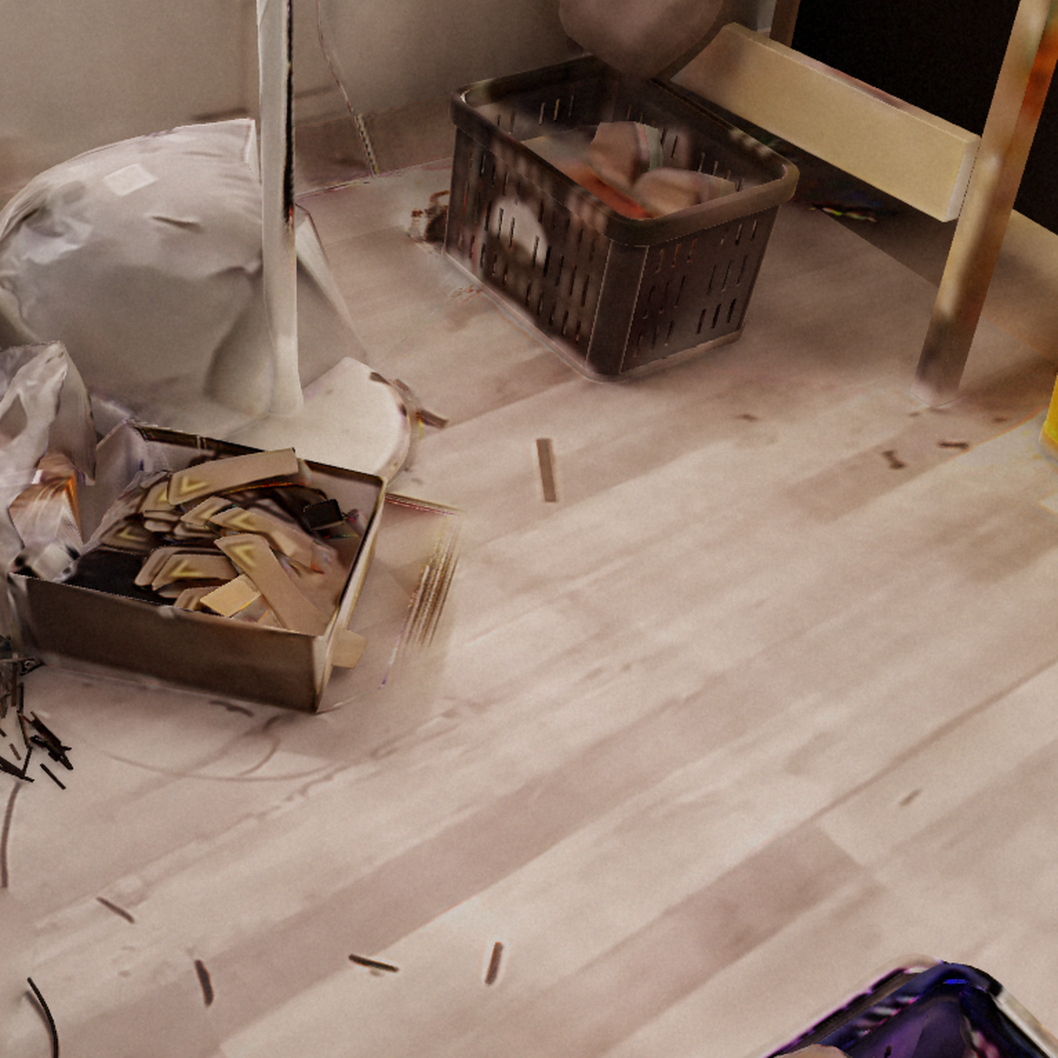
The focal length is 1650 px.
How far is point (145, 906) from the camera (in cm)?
149.4
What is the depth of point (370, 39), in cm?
252.2
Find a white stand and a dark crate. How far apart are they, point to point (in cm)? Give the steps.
White stand: at (355, 424), depth: about 204.0 cm
Dark crate: at (606, 333), depth: about 221.0 cm
Offset across the image: about 33.8 cm
Depth offset = 221.0 - 204.0 = 17.0 cm
Straight-line distance = sqrt(offset across the image^2 + depth offset^2) = sqrt(33.8^2 + 17.0^2) = 37.8 cm
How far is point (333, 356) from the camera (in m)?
2.127
